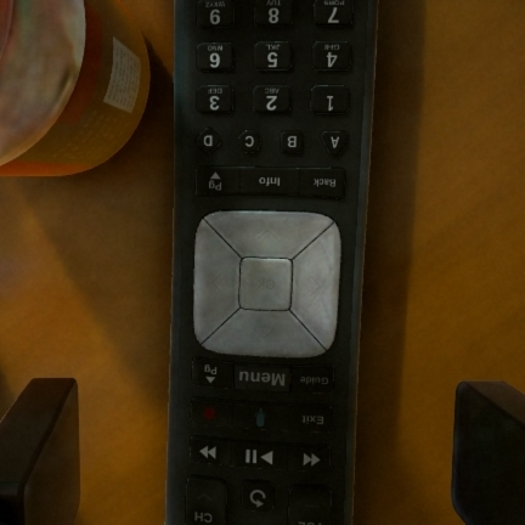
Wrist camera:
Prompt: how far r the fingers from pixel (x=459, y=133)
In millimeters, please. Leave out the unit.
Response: 105

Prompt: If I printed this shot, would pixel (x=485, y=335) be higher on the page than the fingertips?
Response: yes

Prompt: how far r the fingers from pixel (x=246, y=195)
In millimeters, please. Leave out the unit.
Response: 63

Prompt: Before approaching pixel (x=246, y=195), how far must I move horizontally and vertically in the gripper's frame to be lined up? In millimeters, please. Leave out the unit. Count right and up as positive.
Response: (2, 37)

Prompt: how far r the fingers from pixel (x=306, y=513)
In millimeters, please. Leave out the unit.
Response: 66

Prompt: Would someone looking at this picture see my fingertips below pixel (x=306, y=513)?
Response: no

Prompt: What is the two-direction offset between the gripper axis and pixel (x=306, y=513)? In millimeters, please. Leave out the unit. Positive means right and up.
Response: (18, -41)

